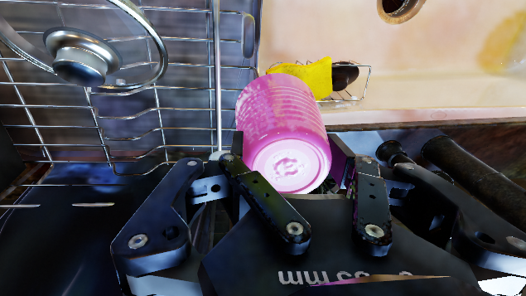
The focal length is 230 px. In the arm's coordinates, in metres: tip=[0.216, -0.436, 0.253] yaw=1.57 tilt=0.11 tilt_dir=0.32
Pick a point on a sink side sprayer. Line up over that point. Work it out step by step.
Sink side sprayer: at (394, 148)
Spot straight below the gripper: (255, 65)
Offset right in the picture ≈ 0.255 m
Offset up in the picture ≈ -0.129 m
Picture right, in the arm's axes = (cos(yaw), sin(yaw)) = (cos(1.57), sin(1.57)) = (0.001, 1.000)
Picture up, in the arm's axes = (-sin(yaw), cos(yaw)) = (-1.000, 0.001)
Move = offset right * picture right + offset up * picture up = 0.255 * (0.001, 1.000) + (-0.129) * (-1.000, 0.001) = (0.129, 0.255) m
Target = tip + move = (0.216, -0.436) + (0.129, 0.255) = (0.345, -0.181) m
Distance to move = sqrt(0.129^2 + 0.255^2) = 0.286 m
Lined up before the move (within 0.02 m)? 0.286 >= 0.02, so no
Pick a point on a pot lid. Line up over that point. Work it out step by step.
Pot lid: at (51, 29)
Spot straight below the gripper: (255, 65)
Offset right in the picture ≈ -0.193 m
Offset up in the picture ≈ 0.062 m
Picture right, in the arm's axes = (cos(yaw), sin(yaw)) = (cos(1.57), sin(1.57)) = (0.001, 1.000)
Picture up, in the arm's axes = (-sin(yaw), cos(yaw)) = (-1.000, 0.001)
Move = offset right * picture right + offset up * picture up = -0.193 * (0.001, 1.000) + 0.062 * (-1.000, 0.001) = (-0.062, -0.193) m
Target = tip + move = (0.216, -0.436) + (-0.062, -0.193) = (0.154, -0.629) m
Distance to move = sqrt((-0.062)^2 + (-0.193)^2) = 0.203 m
Lined up before the move (within 0.02 m)? 0.203 >= 0.02, so no
